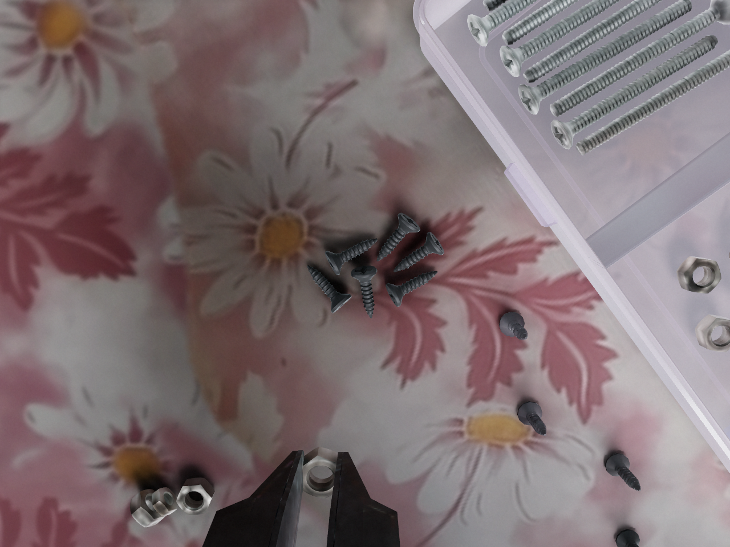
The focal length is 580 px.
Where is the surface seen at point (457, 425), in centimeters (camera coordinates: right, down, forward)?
(3.0, 5.0, 18.9)

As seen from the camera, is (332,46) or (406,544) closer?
(332,46)

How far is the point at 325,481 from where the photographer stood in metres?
0.142

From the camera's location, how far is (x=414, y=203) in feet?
0.579

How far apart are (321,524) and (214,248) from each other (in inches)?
3.90

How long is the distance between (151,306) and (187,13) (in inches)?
3.47

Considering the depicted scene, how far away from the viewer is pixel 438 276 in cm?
18.0

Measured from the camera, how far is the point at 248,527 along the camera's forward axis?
101mm

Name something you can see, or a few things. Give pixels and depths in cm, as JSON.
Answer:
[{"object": "bolt", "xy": [570, 50], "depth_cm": 16.2}, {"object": "dark screw", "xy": [414, 282], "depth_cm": 17.6}, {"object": "hex nut", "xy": [185, 502], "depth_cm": 18.7}]

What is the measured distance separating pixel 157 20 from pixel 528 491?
188mm

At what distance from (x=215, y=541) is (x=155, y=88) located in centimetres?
12.9

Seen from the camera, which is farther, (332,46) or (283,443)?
(283,443)

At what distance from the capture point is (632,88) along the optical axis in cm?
16.3

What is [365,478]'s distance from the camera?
0.629 ft

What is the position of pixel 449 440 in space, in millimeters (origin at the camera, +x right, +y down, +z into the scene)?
(28, 55, 190)

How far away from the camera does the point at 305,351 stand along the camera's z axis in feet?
0.604

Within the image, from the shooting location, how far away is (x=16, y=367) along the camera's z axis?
0.184 meters
